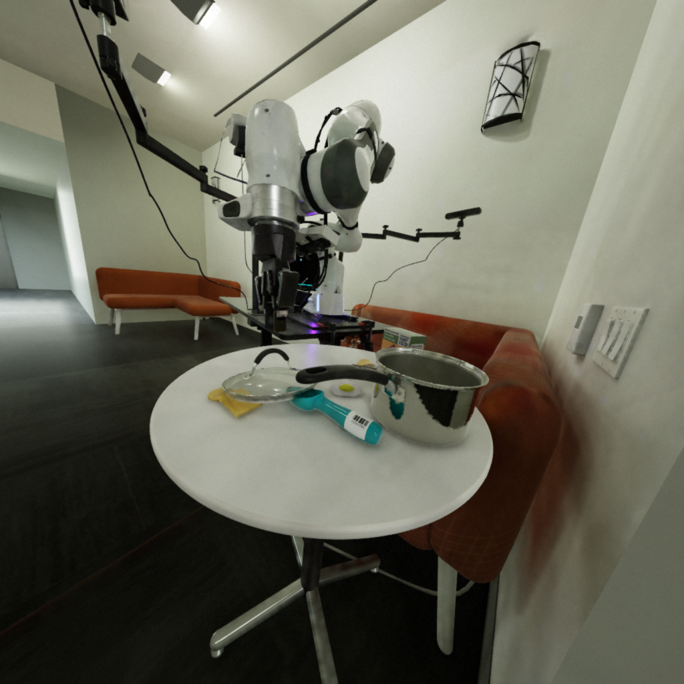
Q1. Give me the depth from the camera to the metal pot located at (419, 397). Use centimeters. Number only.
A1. 30.9

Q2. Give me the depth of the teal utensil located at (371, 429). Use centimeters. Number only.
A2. 30.3

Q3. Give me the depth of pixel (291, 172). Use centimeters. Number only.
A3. 36.1

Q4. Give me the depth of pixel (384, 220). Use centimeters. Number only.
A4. 191.3

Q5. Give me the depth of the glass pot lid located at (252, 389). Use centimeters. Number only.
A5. 35.4

